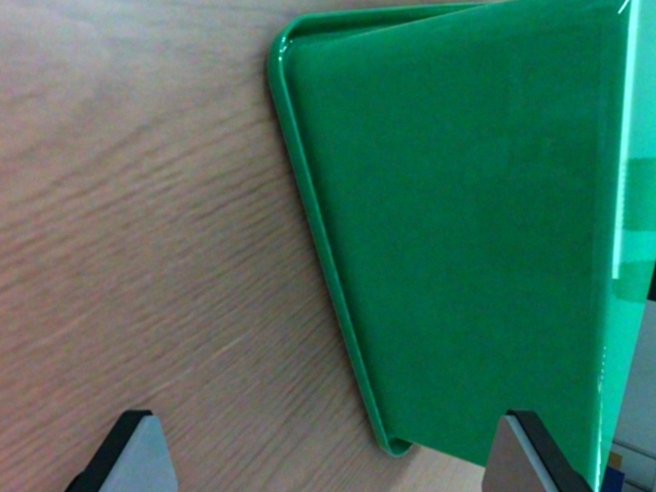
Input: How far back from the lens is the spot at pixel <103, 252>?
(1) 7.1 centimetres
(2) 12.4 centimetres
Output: (2) 12.4 centimetres
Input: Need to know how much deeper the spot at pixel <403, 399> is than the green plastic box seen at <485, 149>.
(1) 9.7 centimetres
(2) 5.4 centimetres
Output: (1) 9.7 centimetres
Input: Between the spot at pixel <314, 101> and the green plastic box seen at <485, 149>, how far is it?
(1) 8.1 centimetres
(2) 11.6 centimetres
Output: (1) 8.1 centimetres
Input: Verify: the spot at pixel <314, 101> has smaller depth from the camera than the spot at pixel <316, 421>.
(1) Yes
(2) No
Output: (1) Yes
